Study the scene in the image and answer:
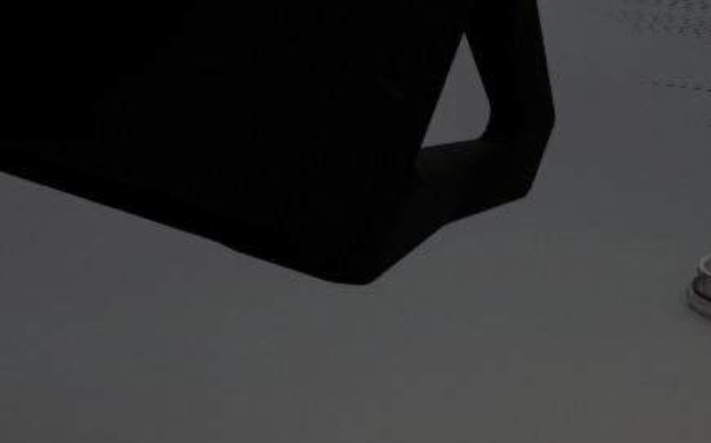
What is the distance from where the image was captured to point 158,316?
0.452 metres

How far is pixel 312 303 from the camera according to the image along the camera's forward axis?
0.463 m

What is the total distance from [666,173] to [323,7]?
0.377 metres

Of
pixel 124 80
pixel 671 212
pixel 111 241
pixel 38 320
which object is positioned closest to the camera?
pixel 124 80

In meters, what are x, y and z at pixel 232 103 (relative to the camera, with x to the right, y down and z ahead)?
(-0.013, -0.013, 0.212)

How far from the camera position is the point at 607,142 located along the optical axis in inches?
23.83

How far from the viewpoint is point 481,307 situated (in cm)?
46.4

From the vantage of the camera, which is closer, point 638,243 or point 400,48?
point 400,48

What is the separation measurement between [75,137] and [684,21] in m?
0.580

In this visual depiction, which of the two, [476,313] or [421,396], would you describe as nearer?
[421,396]

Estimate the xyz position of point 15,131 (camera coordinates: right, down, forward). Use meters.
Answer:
(-0.039, -0.010, 0.226)

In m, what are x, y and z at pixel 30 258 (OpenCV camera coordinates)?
(-0.080, 0.009, 0.488)

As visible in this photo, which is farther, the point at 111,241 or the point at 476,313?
the point at 111,241

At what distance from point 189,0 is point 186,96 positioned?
0.45 inches

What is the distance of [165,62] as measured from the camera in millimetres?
218

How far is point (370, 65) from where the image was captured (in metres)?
0.210

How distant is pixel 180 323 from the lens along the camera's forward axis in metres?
0.449

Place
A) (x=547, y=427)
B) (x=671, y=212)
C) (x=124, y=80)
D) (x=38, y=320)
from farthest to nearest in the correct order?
1. (x=671, y=212)
2. (x=38, y=320)
3. (x=547, y=427)
4. (x=124, y=80)

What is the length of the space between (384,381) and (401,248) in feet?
0.568

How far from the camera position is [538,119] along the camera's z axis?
0.300m

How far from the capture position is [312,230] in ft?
0.698

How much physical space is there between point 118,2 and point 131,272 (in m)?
0.269

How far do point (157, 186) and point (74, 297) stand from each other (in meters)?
0.254
